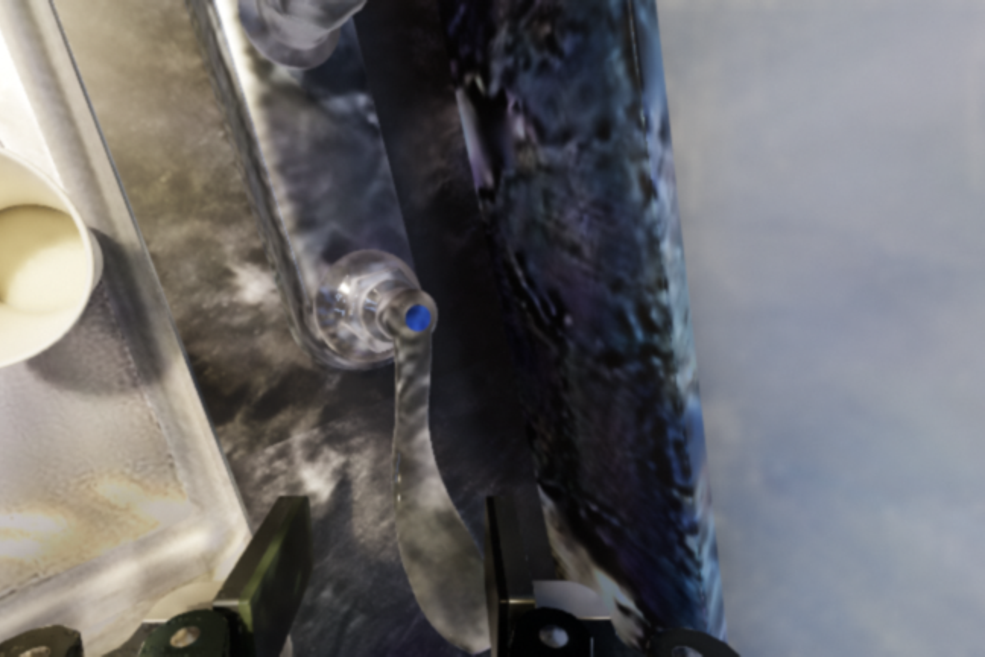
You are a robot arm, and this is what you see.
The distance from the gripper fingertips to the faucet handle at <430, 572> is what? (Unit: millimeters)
roughly 35 millimeters
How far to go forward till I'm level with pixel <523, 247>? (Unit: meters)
roughly 0.106 meters
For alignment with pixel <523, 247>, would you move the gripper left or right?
right
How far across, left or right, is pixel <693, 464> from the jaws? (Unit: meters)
0.098 meters right
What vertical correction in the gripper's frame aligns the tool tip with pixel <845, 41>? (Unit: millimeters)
113 millimeters up
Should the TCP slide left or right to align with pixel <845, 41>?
right
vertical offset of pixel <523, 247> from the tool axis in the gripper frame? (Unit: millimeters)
64 millimeters up
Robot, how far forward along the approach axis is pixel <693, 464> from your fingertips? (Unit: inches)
roughly 2.1 inches
